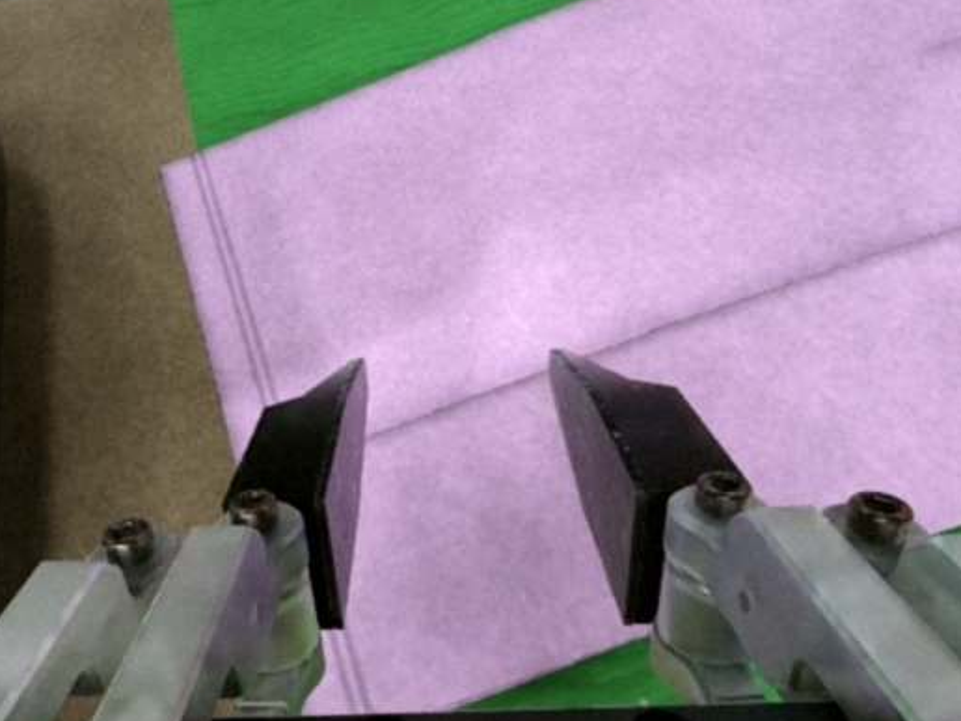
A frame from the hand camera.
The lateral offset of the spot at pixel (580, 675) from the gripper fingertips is 38 millimetres right.
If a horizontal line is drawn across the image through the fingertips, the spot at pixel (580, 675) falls below it.
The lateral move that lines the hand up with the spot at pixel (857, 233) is 129 millimetres right.
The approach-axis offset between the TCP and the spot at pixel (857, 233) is 101 millimetres.
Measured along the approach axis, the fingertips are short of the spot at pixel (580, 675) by 9 millimetres.
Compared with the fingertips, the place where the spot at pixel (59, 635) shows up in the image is lower.
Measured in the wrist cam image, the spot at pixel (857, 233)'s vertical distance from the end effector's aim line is 4 millimetres up.
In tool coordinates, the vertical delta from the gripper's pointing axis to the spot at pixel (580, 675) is 93 millimetres down.
